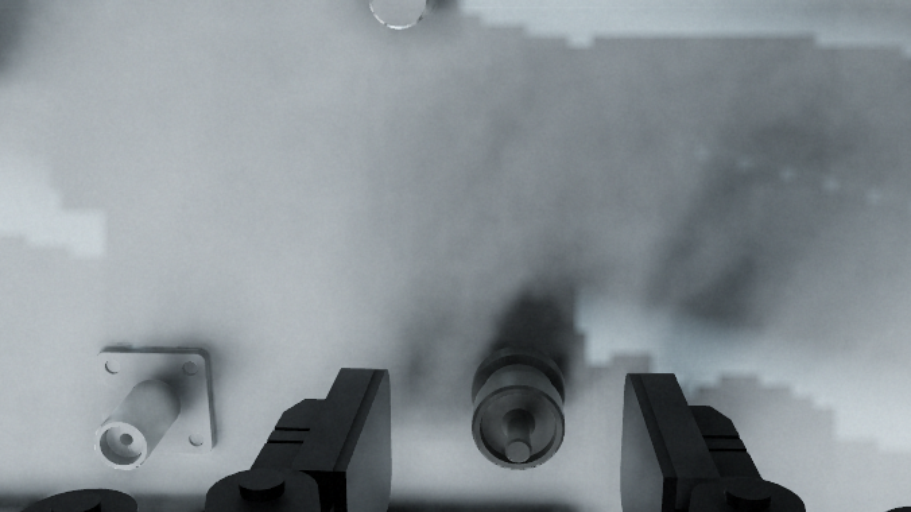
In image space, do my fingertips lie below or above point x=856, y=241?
In the photo, the fingertips are below point x=856, y=241.
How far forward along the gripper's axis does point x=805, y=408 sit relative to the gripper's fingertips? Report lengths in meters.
Point x=805, y=408 is 0.015 meters ahead.
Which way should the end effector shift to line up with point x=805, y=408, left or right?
right
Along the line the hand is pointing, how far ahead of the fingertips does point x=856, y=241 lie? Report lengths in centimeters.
1.4 centimeters more.
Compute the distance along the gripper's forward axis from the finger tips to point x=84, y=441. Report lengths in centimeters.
Estimated 1.5 centimeters.
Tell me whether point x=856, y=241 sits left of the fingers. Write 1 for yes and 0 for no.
0
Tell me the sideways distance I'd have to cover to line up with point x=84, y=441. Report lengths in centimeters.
My estimate is 6.9 centimeters left.
